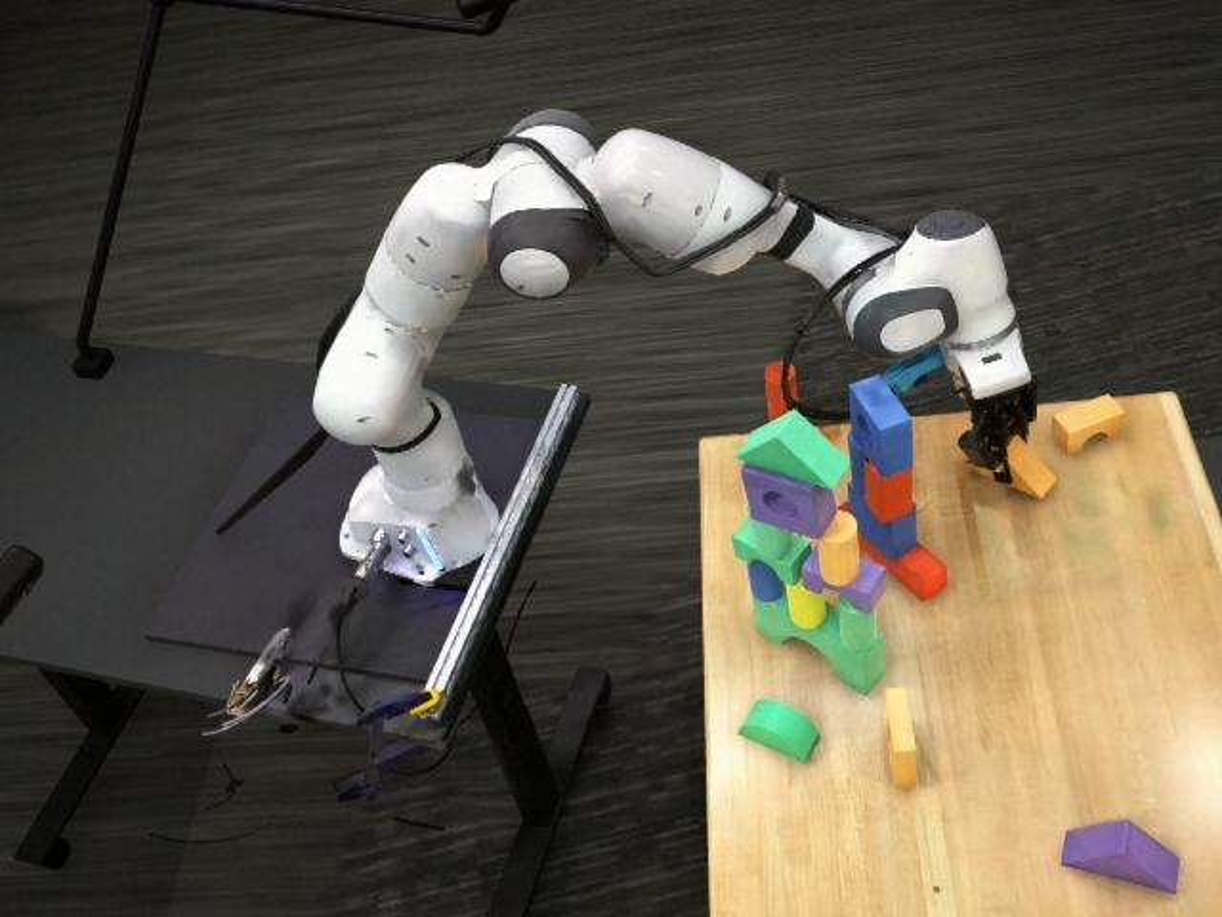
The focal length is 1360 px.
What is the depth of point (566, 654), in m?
2.766
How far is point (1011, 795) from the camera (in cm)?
136.8
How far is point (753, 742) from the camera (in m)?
1.460
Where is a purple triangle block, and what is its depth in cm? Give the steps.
Position in the image: (1133, 853)
Edge pixels: (1116, 878), (1131, 821)
Span in the image = sqrt((1131 - 1116)^2 + (878 - 821)^2) = 59 px
Actual span ≈ 5.8 cm
Depth = focal length * actual span / span in the image = 1360 * 5.8 / 59 = 133.7 cm
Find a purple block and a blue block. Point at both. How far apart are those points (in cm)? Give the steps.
Purple block: at (785, 512), depth ≈ 130.0 cm
Blue block: at (881, 430), depth ≈ 137.4 cm
Gap across the image ≈ 13.3 cm
Depth gap = 137.4 - 130.0 = 7.4 cm
Straight-line distance = sqrt(gap across the image^2 + depth gap^2) = sqrt(13.3^2 + 7.4^2) = 15.2 cm
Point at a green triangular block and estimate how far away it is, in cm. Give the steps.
Position in the image: (774, 440)
Edge pixels: (754, 430), (851, 462)
Span in the image = sqrt((851 - 754)^2 + (462 - 430)^2) = 102 px
Actual span ≈ 9.7 cm
Depth = focal length * actual span / span in the image = 1360 * 9.7 / 102 = 129.3 cm
